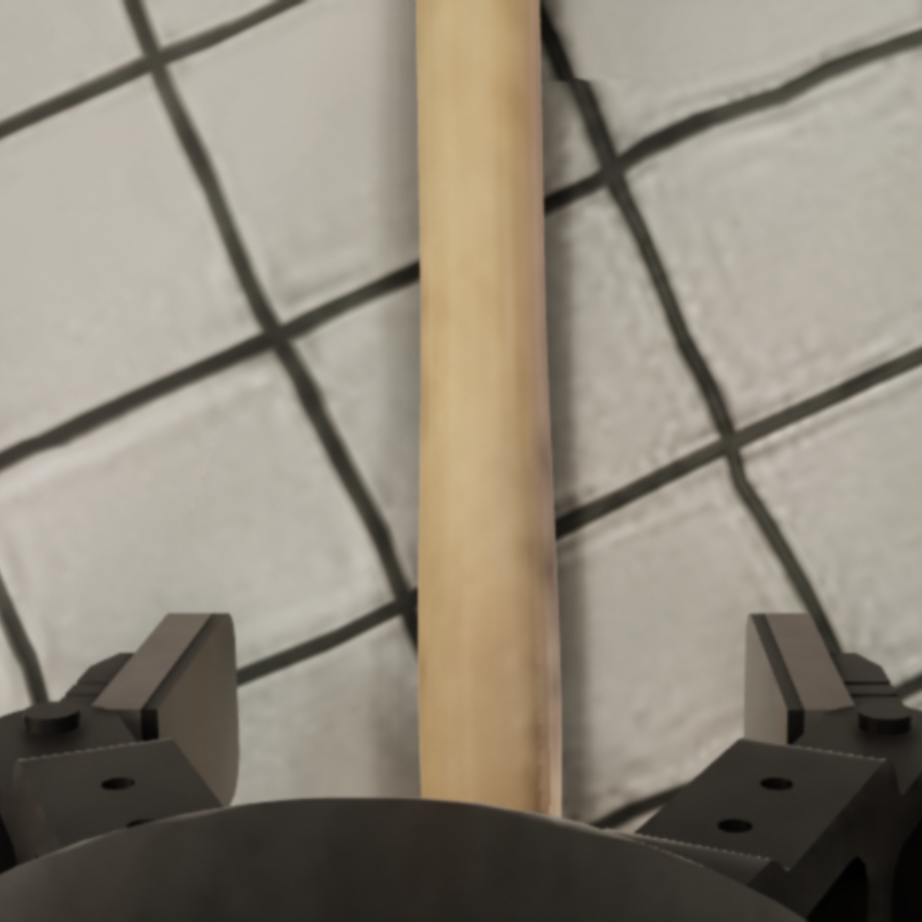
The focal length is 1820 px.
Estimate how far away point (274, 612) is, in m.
0.240
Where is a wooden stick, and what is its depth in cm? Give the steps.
Location: (516, 682)
Endpoints: (421, 409), (548, 408)
Apparent size = √((548 - 421)² + (409 - 408)²) = 127 px
Physical size ≈ 1.6 cm
Distance = focal length · physical size / apparent size = 1820 · 1.6 / 127 = 22.9 cm
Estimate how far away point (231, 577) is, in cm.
23.9
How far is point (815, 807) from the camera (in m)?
0.133
